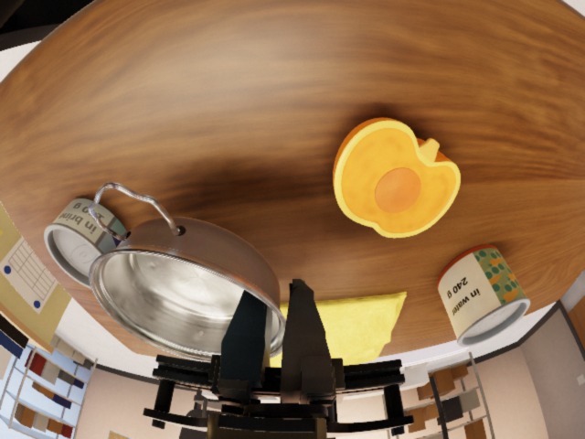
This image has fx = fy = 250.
Question: How far is the point at (378,301) located from the silver metal pot at (183,289)? I need it in centimeters.
Answer: 14.3

Question: Say the depth of the orange toy pumpkin at (394,181). I need it in centimeters.
Answer: 9.5

Question: How far away from the viewer does the silver metal pot at (183,289) sit? I need it in centimeters.
Answer: 13.2

Question: Pick the nearer of the point at (293,182) and the point at (382,126).
Answer: point at (382,126)

Question: how far between the point at (382,126) and the orange toy pumpkin at (394,181)
I need it in centimeters.
Answer: 2.3

Question: Say the depth of the point at (527,110). I need it in centimeters.
Answer: 9.2

